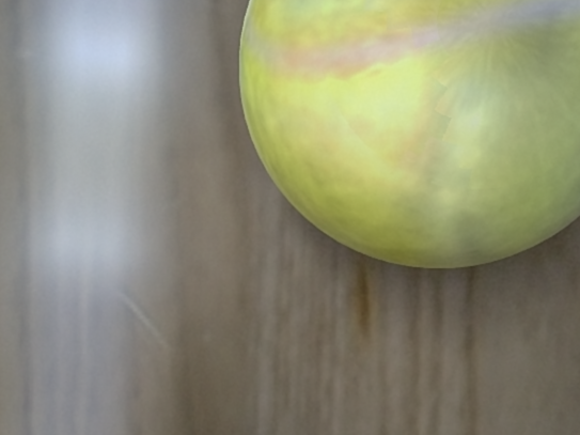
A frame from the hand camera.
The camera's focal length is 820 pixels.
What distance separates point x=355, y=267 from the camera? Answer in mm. 171 mm
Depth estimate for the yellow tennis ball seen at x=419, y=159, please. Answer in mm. 110 mm
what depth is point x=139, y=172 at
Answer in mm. 171 mm
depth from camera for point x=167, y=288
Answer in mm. 171 mm
